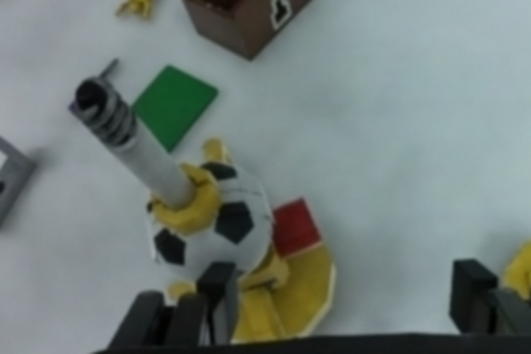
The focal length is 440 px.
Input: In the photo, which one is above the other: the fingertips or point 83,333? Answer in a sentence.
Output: In the photo, the fingertips are above point 83,333.
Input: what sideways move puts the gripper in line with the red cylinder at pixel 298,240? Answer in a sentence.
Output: In the left-right direction, the red cylinder at pixel 298,240 is displaced from the claw by 0.016 m to the left.
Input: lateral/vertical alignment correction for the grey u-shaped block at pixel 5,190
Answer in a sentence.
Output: Centering the claw on the grey u-shaped block at pixel 5,190 means moving it 0.237 m to the left and 0.005 m up.
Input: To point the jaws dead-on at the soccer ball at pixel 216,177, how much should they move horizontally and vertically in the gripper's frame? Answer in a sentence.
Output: The alignment correction needed for the soccer ball at pixel 216,177 in the gripper frame is 0.040 m to the left and 0.032 m up.
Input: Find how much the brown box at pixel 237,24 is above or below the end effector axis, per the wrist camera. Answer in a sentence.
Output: In the wrist view, the vertical jog that puts the tool tip in line with the brown box at pixel 237,24 is 0.115 m up.
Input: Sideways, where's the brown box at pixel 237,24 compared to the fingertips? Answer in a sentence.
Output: Laterally, the brown box at pixel 237,24 lies away from the gripper tips by 0.060 m to the left.
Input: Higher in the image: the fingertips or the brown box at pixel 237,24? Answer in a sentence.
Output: In the image, the brown box at pixel 237,24 appears higher than the fingertips.
